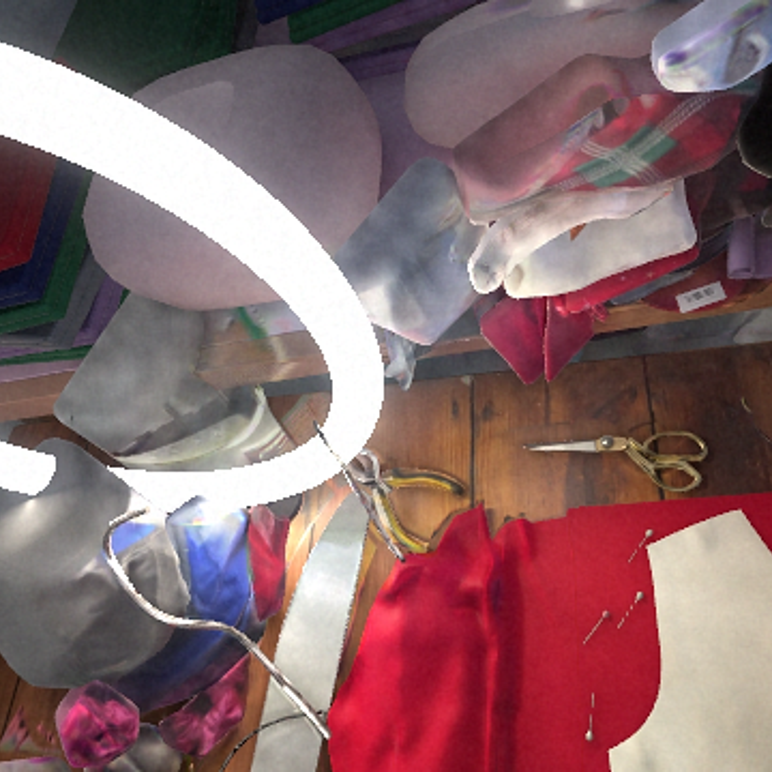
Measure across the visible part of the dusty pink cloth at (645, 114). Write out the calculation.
Physical size ≈ 21.7 cm
Opposite edges: (452, 156), (758, 91)
Apparent size = √((758 − 452)² + (156 − 91)²) = 313 px
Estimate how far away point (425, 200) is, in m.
0.47
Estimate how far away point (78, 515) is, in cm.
55.8
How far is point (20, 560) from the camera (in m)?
0.57
